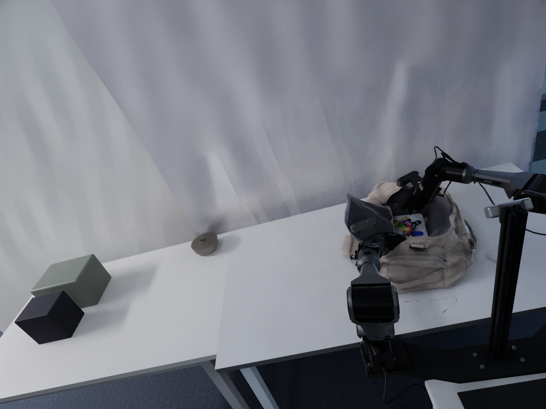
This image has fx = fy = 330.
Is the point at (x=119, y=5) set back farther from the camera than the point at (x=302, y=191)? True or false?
false
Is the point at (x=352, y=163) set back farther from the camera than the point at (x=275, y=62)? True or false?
true
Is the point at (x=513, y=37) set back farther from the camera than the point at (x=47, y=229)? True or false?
false
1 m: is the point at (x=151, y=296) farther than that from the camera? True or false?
true
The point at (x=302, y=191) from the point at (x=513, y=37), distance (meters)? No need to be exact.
1.1 m
